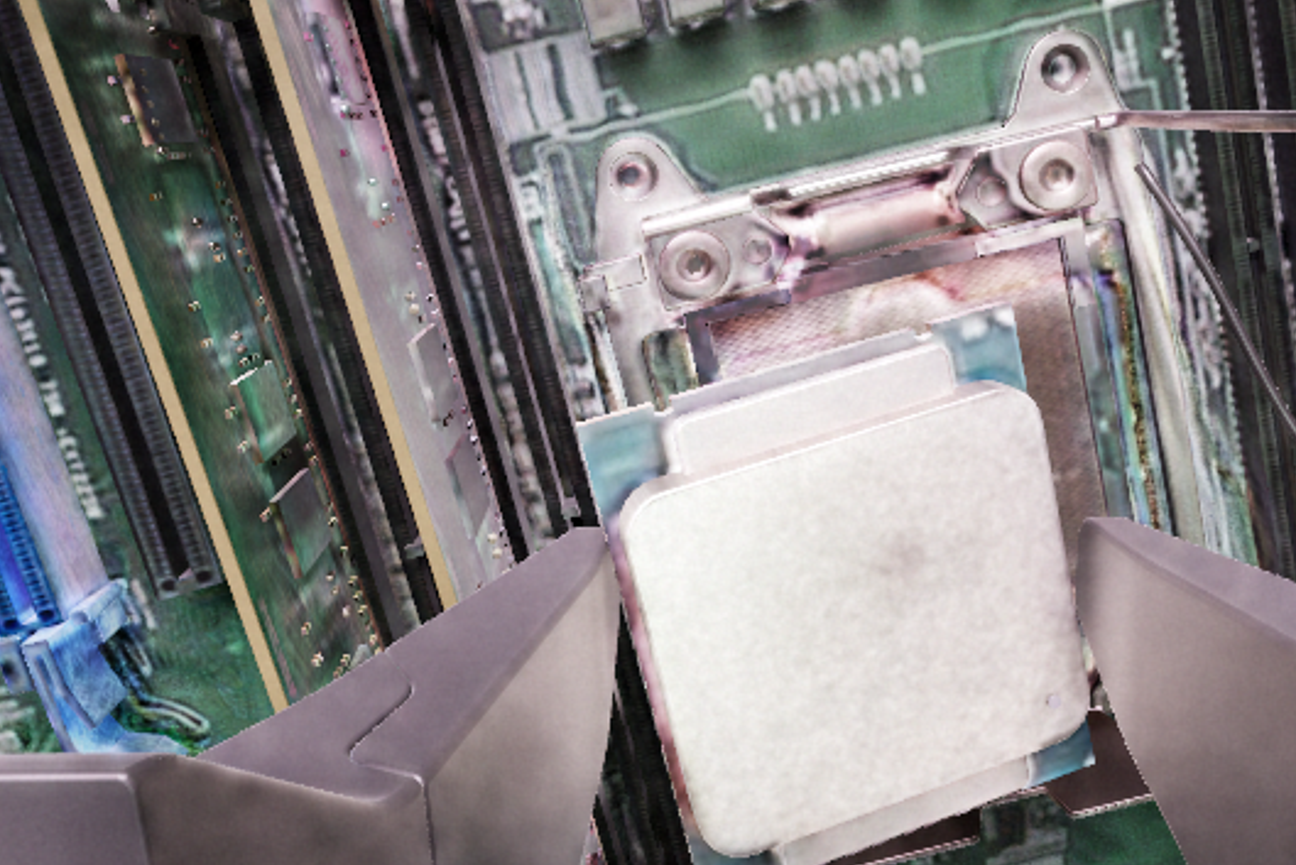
1. how wide would u say the silver processor @ (885, 552) is
Tell me briefly.
Approximately 4.3 cm.
2. Measure the straight-line distance from the ram module @ (385, 241) to the silver processor @ (885, 552). Tell me briefly.
Best guess: 6.3 cm.
